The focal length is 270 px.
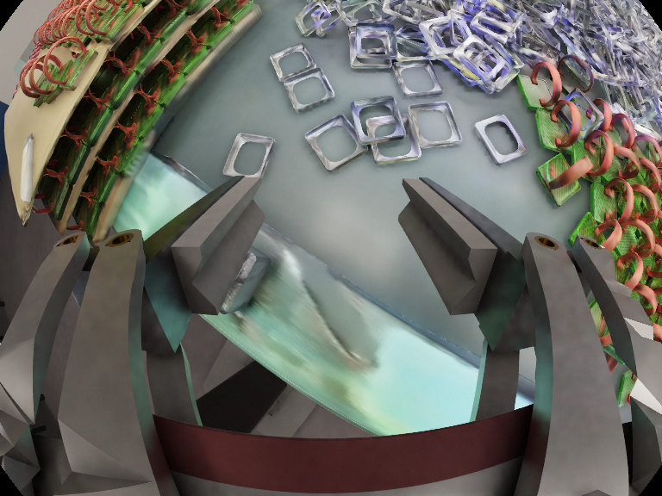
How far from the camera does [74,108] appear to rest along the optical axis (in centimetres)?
14.2

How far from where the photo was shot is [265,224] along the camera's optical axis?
9.03 inches

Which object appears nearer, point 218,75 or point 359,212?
point 359,212

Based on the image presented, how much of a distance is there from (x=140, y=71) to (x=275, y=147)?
7.06 inches

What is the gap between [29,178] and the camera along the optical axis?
13.9 centimetres

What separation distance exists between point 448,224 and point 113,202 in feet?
1.122

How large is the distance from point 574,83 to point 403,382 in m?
0.387

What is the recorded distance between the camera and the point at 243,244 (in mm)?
87

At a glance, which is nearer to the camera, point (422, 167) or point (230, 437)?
point (230, 437)

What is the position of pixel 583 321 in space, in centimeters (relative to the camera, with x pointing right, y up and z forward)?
(3.3, -1.0, 2.4)

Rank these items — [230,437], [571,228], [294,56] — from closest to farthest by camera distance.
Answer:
[230,437] → [571,228] → [294,56]

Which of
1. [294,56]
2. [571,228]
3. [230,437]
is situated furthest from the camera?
[294,56]

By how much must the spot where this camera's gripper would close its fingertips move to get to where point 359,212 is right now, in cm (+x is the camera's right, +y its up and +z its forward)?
(2.3, 0.6, 10.5)

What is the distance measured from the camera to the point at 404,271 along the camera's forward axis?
0.212 metres

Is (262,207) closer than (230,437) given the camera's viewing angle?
No

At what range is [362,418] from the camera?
201mm

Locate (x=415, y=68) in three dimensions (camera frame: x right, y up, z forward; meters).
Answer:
(0.086, 0.183, 0.227)

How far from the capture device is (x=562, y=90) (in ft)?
0.652

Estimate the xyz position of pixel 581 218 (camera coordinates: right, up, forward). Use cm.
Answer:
(24.9, 3.0, 18.9)

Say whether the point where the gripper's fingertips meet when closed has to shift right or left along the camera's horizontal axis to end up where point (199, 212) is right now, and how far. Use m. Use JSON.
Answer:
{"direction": "left", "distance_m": 0.036}

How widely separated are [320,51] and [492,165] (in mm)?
214

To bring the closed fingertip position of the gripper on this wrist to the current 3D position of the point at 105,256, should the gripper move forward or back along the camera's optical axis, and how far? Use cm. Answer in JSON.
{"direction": "back", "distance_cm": 8.0}

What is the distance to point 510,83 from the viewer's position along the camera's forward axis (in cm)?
21.1

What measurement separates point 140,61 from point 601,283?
0.352 m

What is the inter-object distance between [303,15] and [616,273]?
17.98 inches

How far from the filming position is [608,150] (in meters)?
0.146

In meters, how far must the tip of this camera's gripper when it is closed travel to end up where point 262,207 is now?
0.132
